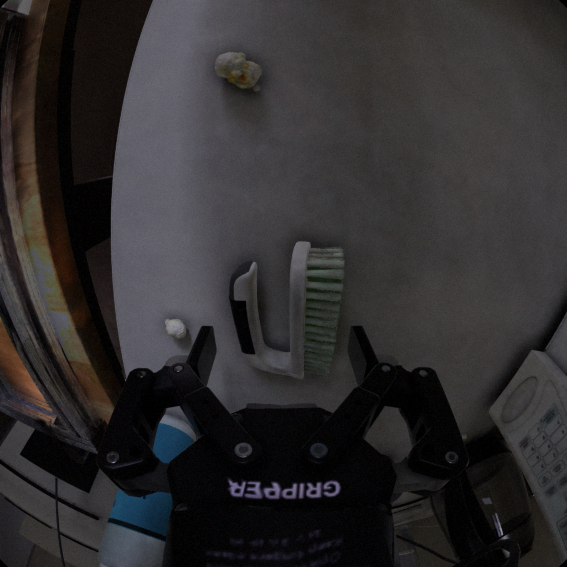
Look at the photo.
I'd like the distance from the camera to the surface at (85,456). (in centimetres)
roughly 26.5 centimetres
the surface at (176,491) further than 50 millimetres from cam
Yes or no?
yes
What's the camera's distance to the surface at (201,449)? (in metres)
roughly 0.085 metres
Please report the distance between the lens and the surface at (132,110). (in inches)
roughly 5.1 inches
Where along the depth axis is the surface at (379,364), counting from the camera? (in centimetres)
roughly 12.4 centimetres
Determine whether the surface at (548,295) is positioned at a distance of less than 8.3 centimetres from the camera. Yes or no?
no
